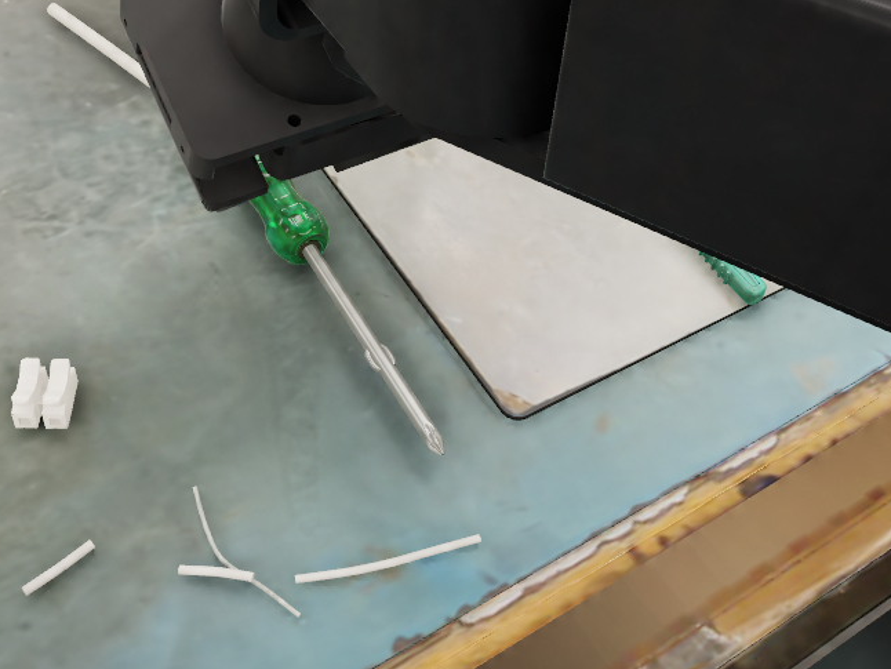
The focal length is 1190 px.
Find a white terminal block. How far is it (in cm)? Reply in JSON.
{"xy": [64, 384], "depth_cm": 38.7}
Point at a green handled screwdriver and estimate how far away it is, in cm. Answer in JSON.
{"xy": [299, 220], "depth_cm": 43.4}
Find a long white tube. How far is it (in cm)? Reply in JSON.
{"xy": [97, 40], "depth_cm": 52.9}
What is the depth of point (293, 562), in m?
0.358
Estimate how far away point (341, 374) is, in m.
0.409
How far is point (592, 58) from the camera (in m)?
0.217
